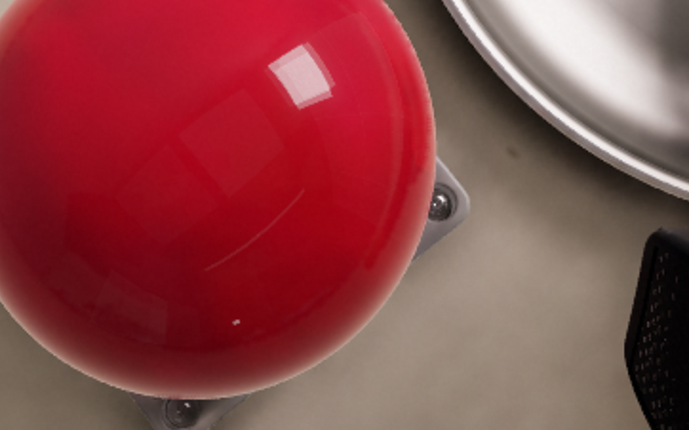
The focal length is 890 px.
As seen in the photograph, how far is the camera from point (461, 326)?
0.681 ft

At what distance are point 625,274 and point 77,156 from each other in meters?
0.133

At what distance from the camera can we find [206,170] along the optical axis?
5.22 inches

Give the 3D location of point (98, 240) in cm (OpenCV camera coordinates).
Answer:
(-3.8, 0.4, 13.5)

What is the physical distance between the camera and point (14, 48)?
0.142m

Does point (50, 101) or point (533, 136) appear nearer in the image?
point (50, 101)

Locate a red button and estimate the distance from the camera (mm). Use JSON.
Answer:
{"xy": [179, 124], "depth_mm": 132}

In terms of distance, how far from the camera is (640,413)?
20.7 centimetres

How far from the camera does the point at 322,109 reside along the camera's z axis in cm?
13.9

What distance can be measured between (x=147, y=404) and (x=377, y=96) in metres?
0.082

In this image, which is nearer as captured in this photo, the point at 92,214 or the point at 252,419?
the point at 92,214

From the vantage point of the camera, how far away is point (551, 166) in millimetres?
213

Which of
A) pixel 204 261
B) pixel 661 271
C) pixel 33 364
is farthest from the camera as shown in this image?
pixel 33 364

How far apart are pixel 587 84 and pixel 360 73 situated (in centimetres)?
8.6

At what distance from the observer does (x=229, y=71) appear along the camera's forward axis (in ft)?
0.442

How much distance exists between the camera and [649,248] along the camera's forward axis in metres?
0.117

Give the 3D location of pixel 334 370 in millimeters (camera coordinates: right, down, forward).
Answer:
(-2, 36, 205)

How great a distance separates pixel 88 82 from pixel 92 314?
3.7 cm
